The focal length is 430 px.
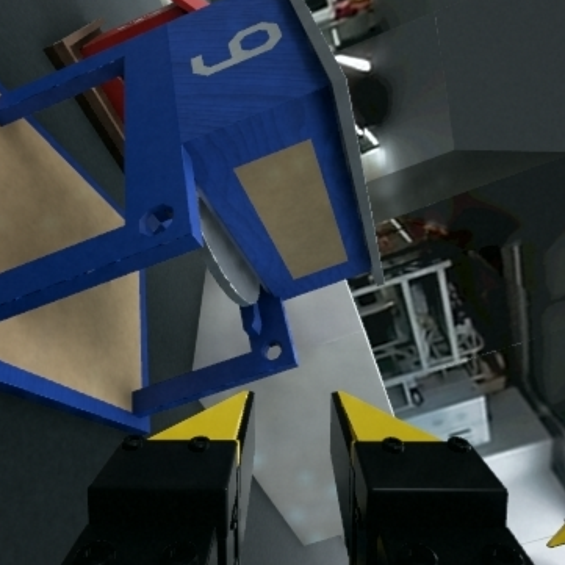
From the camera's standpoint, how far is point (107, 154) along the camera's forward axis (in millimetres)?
336

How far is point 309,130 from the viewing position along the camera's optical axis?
156mm

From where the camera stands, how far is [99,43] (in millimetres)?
326

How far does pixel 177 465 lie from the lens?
0.231ft

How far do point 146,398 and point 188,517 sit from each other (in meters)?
0.191

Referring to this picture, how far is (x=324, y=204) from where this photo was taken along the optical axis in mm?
192

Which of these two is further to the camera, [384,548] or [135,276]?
[135,276]

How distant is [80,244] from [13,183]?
10.0cm

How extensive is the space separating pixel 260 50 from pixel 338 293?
0.782 ft

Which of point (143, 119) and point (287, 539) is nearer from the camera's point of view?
point (143, 119)

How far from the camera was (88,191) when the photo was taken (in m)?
0.273

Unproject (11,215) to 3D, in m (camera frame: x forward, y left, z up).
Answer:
(0.198, 0.126, 0.032)

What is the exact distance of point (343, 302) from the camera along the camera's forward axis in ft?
1.183

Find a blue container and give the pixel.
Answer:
(257, 129)

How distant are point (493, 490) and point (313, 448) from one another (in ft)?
1.174

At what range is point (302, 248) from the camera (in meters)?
0.216

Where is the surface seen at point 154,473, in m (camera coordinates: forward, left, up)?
(0.068, 0.020, -0.030)

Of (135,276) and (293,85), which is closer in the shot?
(293,85)
